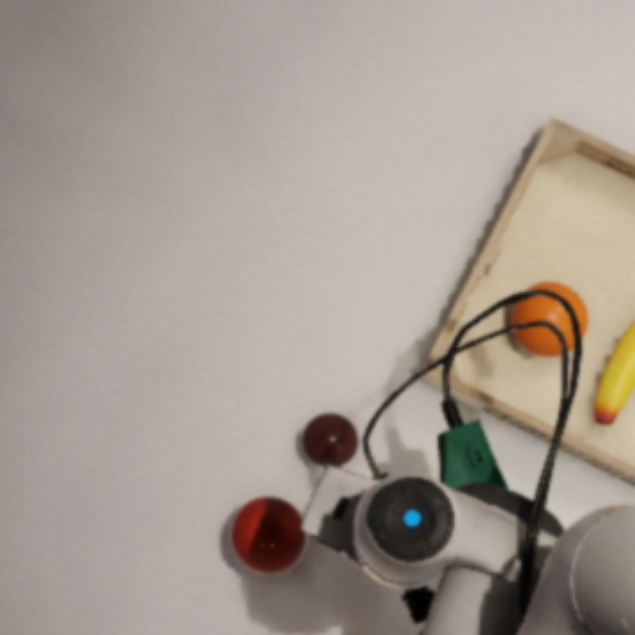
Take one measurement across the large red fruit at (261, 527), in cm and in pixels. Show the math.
Real size: about 7.3 cm
Opposite edges: (241, 507), (296, 562)
Size in pixels = sqrt((296 - 241)^2 + (562 - 507)^2) = 78 px
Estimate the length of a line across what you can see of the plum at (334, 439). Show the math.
Real size: about 5.5 cm
Opposite edges: (301, 439), (359, 439)
Size in pixels = 359 - 301 = 58 px
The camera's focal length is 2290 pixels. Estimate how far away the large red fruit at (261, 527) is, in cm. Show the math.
Depth = focal length * real size / size in pixels = 2290 * 7.3 / 78 = 214.3 cm
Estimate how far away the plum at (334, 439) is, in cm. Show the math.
Depth = focal length * real size / size in pixels = 2290 * 5.5 / 58 = 217.2 cm
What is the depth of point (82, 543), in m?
2.228
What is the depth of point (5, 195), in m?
2.299
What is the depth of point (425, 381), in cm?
222.3
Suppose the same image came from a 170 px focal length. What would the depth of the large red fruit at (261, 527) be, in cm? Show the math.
Depth = focal length * real size / size in pixels = 170 * 7.3 / 78 = 15.9 cm
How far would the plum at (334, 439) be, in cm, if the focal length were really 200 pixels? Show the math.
Depth = focal length * real size / size in pixels = 200 * 5.5 / 58 = 19.0 cm
